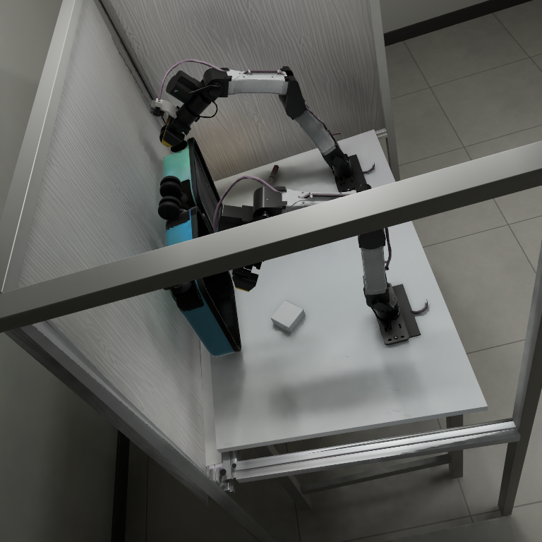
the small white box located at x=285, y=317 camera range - 1.6 m
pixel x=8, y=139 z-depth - 2.1 m
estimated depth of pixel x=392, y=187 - 0.7 m
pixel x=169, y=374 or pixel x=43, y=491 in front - pixel x=169, y=374
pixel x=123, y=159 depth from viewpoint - 1.5 m
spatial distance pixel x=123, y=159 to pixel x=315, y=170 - 0.8 m
